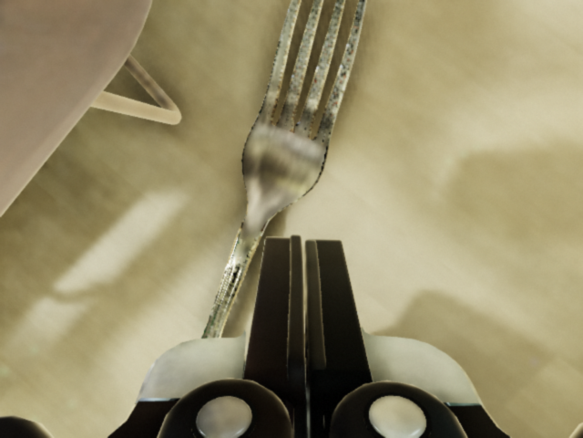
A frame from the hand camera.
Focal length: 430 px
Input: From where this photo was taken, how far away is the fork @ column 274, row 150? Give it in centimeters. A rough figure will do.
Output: 14 cm
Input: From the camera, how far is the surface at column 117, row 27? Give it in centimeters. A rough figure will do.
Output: 8 cm
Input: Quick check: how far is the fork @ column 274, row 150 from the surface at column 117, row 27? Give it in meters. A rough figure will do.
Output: 0.07 m
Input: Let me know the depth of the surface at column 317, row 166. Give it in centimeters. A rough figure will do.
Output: 14 cm
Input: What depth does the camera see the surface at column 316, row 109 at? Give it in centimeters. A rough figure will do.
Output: 13 cm
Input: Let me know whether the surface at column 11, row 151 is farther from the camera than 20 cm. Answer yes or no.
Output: no
